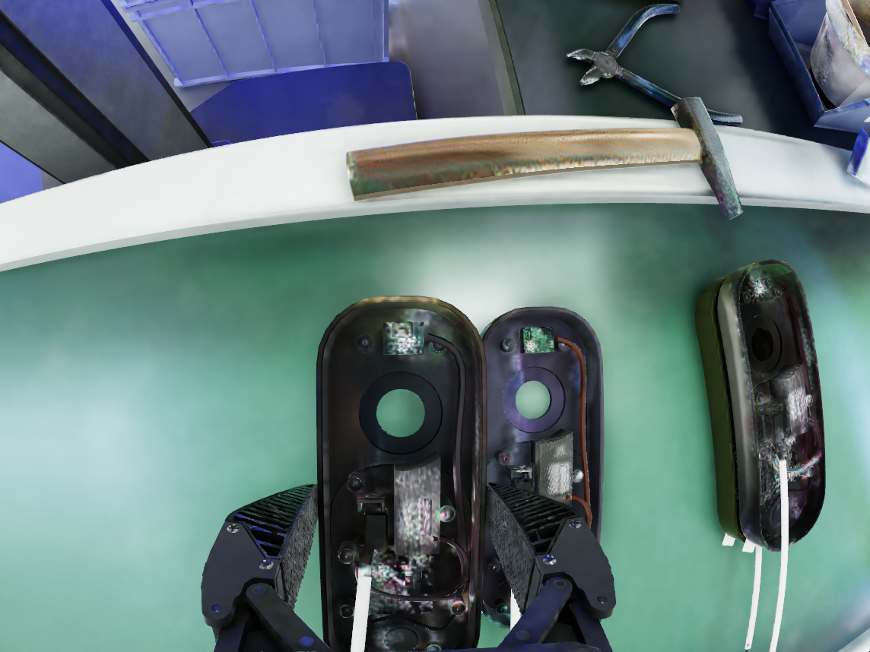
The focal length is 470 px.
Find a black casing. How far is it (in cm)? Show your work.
Pixel: (376, 562)
Edges: (317, 473), (486, 473)
Size in the image = 486 - 317 = 169 px
Actual size ≈ 7.1 cm
Depth = focal length · actual size / size in the image = 470 · 7.1 / 169 = 19.7 cm
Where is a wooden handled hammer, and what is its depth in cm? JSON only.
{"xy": [574, 148], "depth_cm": 24.4}
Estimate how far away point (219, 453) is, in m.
0.257
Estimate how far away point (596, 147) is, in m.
0.244
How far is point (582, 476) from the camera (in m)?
0.228
